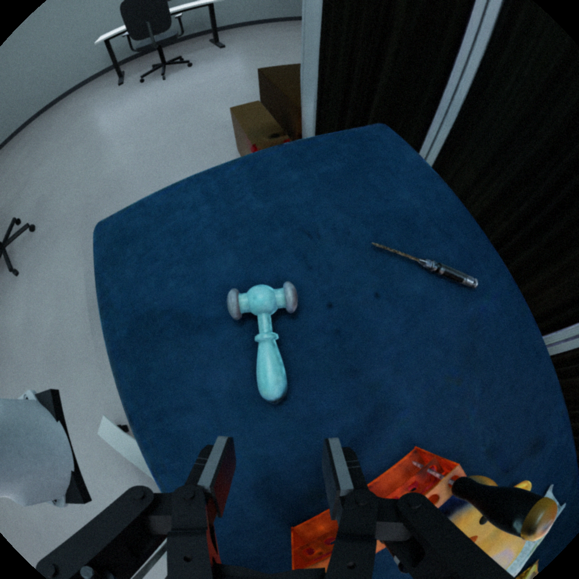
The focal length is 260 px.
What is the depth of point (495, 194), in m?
0.381
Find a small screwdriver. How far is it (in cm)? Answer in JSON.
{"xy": [441, 267], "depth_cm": 30.6}
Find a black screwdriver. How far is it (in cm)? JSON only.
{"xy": [497, 497], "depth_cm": 8.9}
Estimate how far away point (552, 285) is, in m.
0.320
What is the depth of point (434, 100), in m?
0.384
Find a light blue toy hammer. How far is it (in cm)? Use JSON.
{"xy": [271, 363], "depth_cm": 25.1}
